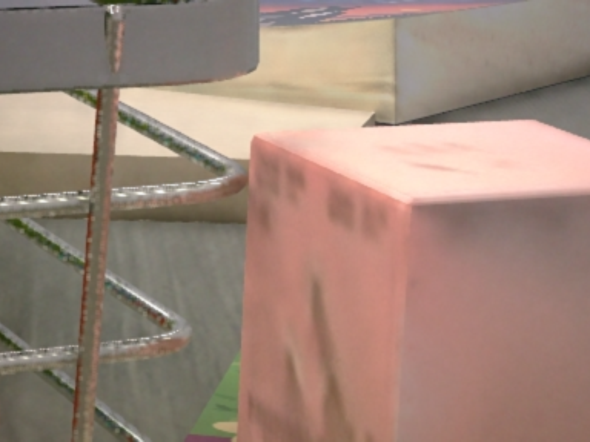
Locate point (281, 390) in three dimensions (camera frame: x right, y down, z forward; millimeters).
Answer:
(-2, 29, 473)

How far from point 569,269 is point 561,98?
0.590m

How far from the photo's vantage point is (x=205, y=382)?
0.645 meters

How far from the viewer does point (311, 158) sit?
46.0 centimetres

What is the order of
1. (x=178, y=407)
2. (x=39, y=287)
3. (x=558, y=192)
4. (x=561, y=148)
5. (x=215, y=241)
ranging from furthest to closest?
(x=215, y=241), (x=39, y=287), (x=178, y=407), (x=561, y=148), (x=558, y=192)

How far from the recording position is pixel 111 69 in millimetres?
448

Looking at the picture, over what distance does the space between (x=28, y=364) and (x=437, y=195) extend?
7.9 cm

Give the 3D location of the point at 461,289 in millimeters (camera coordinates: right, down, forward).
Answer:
(26, 11, 436)

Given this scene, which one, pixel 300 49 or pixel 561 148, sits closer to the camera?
pixel 561 148

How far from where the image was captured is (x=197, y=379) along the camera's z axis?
648 millimetres

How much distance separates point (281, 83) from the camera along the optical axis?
99.8 centimetres

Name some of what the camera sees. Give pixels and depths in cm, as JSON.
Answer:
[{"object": "metal dish rack", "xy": [180, 48], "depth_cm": 45.2}]

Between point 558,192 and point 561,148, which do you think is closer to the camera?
point 558,192

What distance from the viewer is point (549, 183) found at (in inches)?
17.66

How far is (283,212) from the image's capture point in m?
0.469

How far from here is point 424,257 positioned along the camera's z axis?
43.2 cm

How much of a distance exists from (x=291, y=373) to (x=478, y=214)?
0.053m

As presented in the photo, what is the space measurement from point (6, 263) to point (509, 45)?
319 mm
